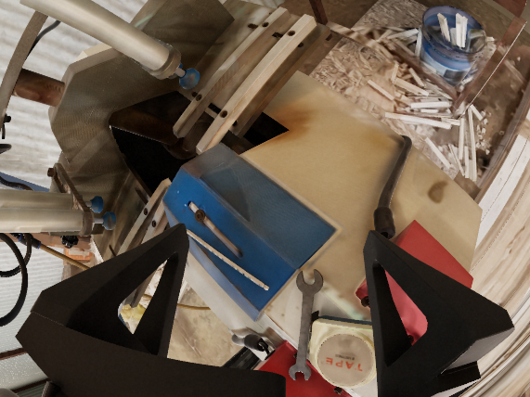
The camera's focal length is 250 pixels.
- fingertips nearer the hex key or the spot at pixel (x=209, y=213): the hex key
- L/R offset from the gripper to the spot at pixel (x=460, y=277): 18.1 cm to the right
- lateral correction for the spot at pixel (x=268, y=184): 1.4 cm to the left
